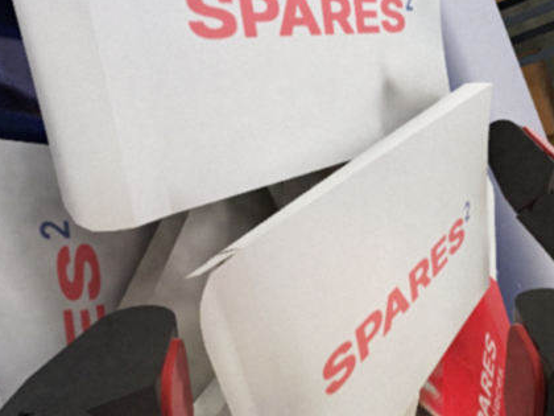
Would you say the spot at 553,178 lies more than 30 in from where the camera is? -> no
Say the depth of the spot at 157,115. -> 6.9 in
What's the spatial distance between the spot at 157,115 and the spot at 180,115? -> 0.3 in
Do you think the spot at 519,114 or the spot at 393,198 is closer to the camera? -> the spot at 393,198
